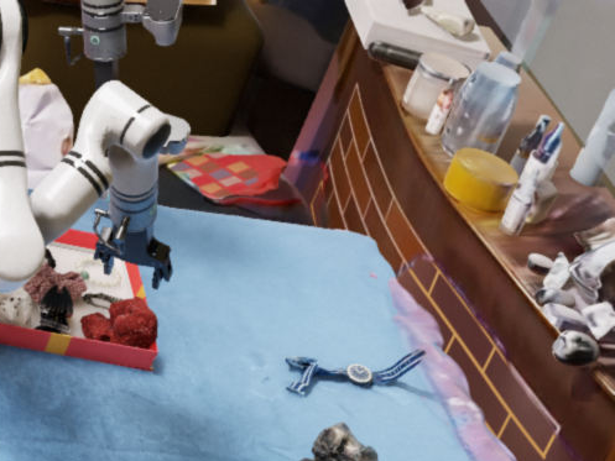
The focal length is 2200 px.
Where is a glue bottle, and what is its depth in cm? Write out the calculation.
Location: (517, 203)
Endpoints: (506, 232), (538, 168)
Apparent size = sqrt((538 - 506)^2 + (232 - 168)^2) = 72 px
Physical size: about 11.3 cm
Distance = focal length * physical size / apparent size = 2200 * 11.3 / 72 = 345.3 cm
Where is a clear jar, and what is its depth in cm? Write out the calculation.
Location: (478, 110)
Endpoints: (454, 102), (509, 124)
Apparent size = sqrt((509 - 454)^2 + (124 - 102)^2) = 59 px
Physical size: about 9.5 cm
Distance = focal length * physical size / apparent size = 2200 * 9.5 / 59 = 354.2 cm
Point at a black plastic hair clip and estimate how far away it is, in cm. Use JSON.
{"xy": [51, 297], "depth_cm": 290.9}
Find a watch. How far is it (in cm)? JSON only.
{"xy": [411, 360], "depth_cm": 303.0}
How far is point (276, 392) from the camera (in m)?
2.961
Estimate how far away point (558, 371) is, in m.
3.178
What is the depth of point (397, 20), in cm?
377.8
